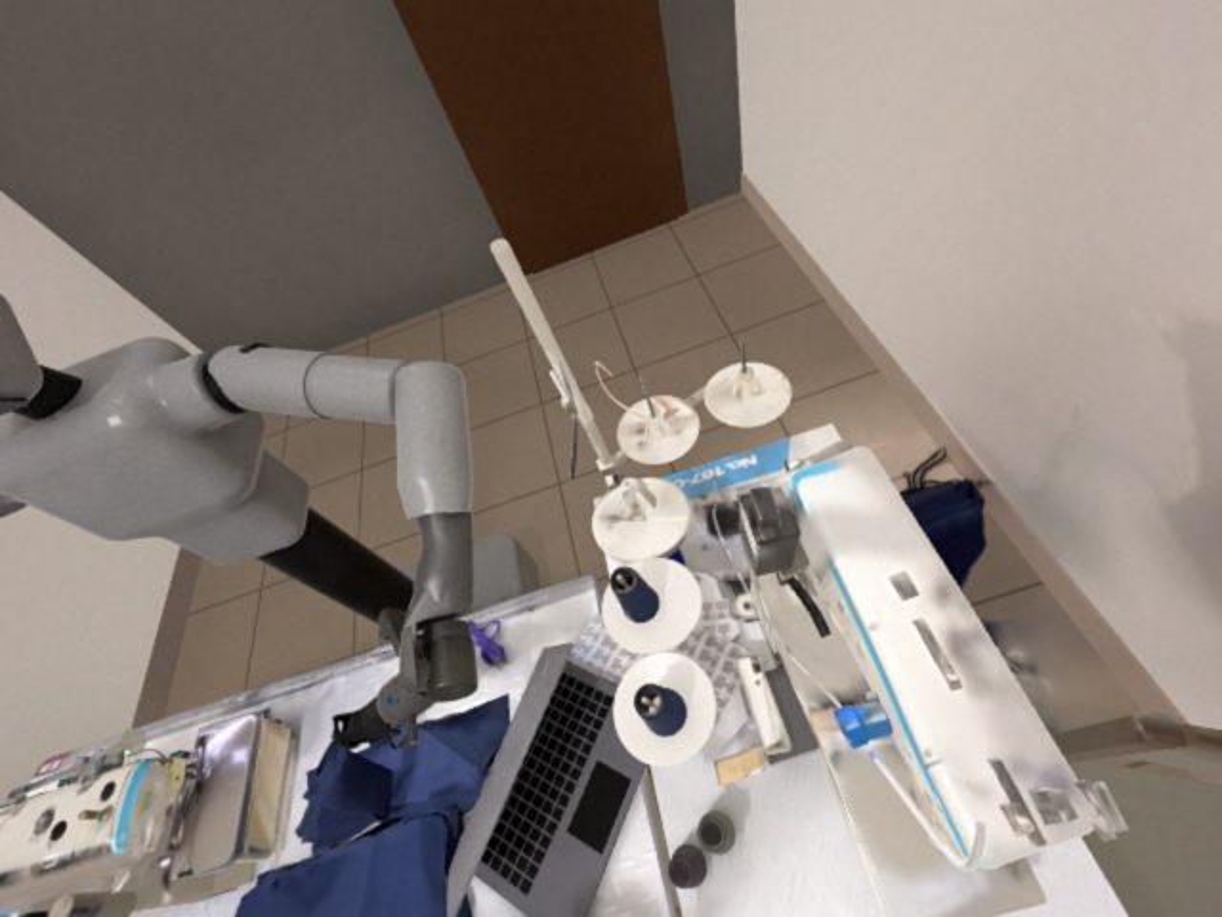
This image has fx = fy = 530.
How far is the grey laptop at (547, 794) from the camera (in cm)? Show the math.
True span ≈ 20.2 cm
Opposite edges: (490, 772), (622, 824)
Apparent span = √((622 − 490)² + (824 − 772)²) = 142 px
Depth = focal length × true span / apparent span = 530 × 20.2 / 142 = 75.4 cm
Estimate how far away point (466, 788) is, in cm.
84.1
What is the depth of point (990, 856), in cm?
44.0
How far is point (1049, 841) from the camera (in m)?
0.437
